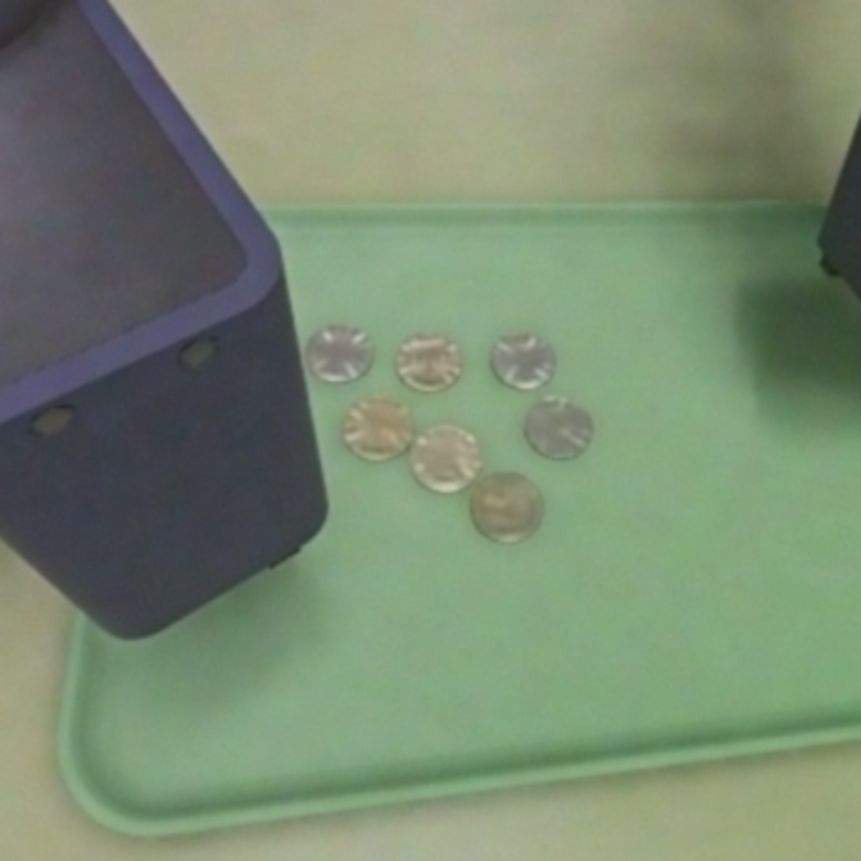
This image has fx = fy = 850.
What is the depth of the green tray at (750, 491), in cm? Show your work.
True size ≈ 20.6 cm
Edge pixels: (490, 203), (571, 779)
Size in the image = √((571 − 490)² + (779 − 203)²) = 582 px
Distance from the camera = focal length × true size / size in the image = 850 × 20.6 / 582 = 30.1 cm
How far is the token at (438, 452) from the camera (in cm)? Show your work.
True size ≈ 2.4 cm
Edge pixels: (420, 434), (471, 484)
Size in the image = √((471 − 420)² + (484 − 434)²) = 71 px
Distance from the camera = focal length × true size / size in the image = 850 × 2.4 / 71 = 28.7 cm
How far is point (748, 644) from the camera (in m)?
0.261
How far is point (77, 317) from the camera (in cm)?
9.8
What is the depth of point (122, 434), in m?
0.105
